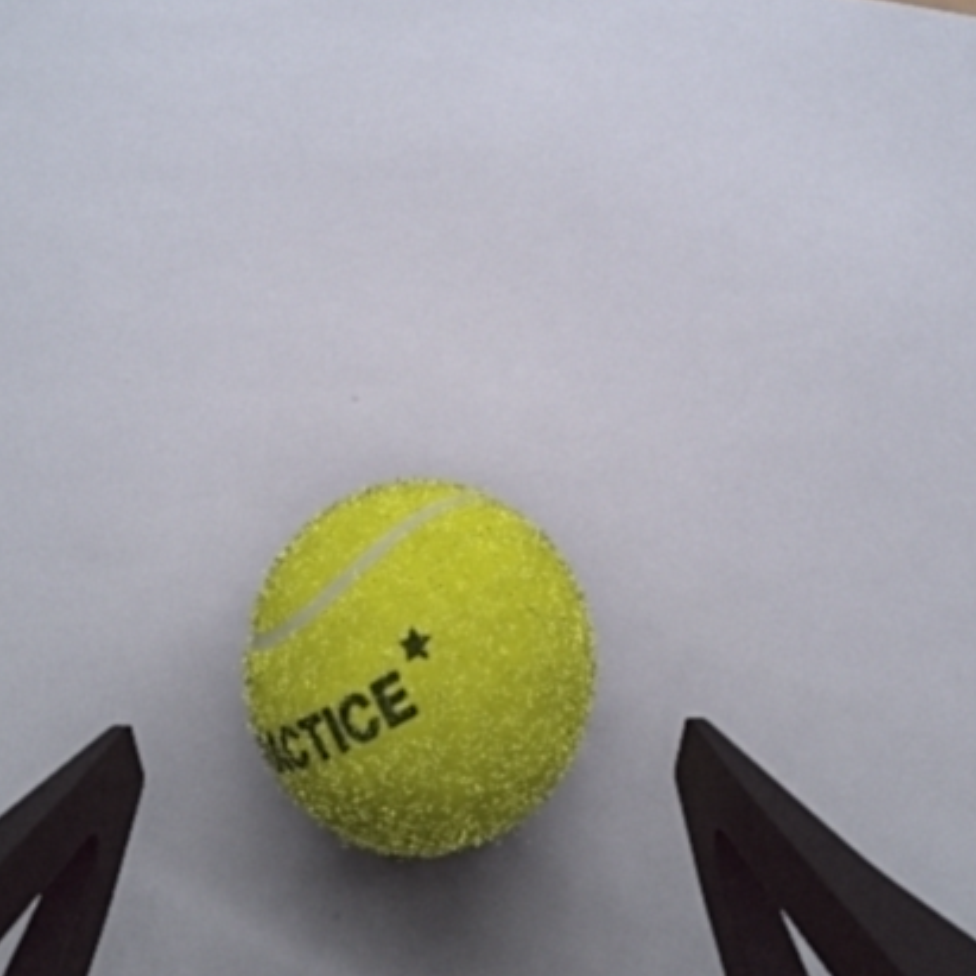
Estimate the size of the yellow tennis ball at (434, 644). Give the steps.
Real span ≈ 6.0 cm
Edge pixels: (318, 819), (521, 515)
Apparent span = √((521 - 318)² + (819 - 515)²) = 366 px
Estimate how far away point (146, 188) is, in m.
0.249
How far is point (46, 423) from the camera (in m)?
0.194
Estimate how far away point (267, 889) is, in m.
0.134
